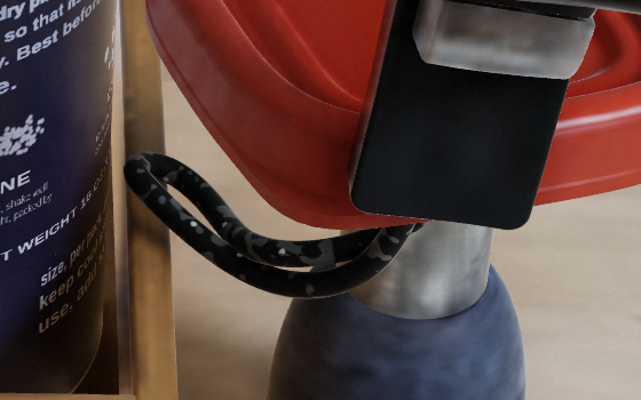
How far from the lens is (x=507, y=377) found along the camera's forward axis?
59.1 cm

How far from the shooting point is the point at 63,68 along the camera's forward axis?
571 millimetres

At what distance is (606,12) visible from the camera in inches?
18.16

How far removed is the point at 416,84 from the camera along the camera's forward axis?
16.24 inches

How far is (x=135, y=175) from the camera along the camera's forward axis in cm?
58.4

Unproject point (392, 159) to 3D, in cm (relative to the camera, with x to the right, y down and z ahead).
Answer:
(0.8, -0.5, 41.9)

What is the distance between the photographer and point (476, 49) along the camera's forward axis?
1.303 ft

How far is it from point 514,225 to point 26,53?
0.505 feet

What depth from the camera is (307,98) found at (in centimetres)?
43.2

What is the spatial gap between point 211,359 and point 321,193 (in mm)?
214

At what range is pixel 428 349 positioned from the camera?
1.905 feet

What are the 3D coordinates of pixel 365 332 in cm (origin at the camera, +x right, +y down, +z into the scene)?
(0.7, 2.1, 58.1)

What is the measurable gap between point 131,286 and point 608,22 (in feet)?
0.454

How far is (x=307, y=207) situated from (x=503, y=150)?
26mm

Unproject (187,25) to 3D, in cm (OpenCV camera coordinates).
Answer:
(-1.6, -2.2, 44.7)

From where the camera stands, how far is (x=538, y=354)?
25.61 inches

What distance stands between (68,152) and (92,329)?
0.048 metres
